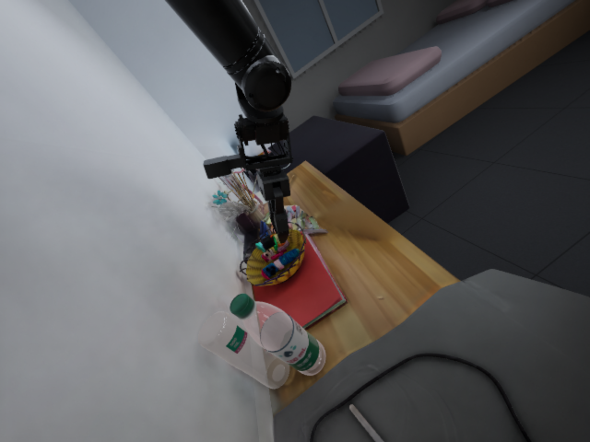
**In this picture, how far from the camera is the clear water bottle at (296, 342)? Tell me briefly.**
Looks like 37.3 centimeters.

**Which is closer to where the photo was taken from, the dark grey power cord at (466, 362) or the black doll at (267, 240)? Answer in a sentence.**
The dark grey power cord is closest.

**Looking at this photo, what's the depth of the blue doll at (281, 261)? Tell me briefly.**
Roughly 63.6 centimeters from the viewpoint.

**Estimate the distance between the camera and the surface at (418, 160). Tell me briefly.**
About 191.6 centimeters from the camera.

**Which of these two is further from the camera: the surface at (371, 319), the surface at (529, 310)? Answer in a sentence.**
The surface at (371, 319) sits farther back.

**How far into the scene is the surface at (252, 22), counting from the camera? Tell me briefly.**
About 30.7 centimeters from the camera.

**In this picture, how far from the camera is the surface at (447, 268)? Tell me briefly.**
Around 118.3 centimeters.

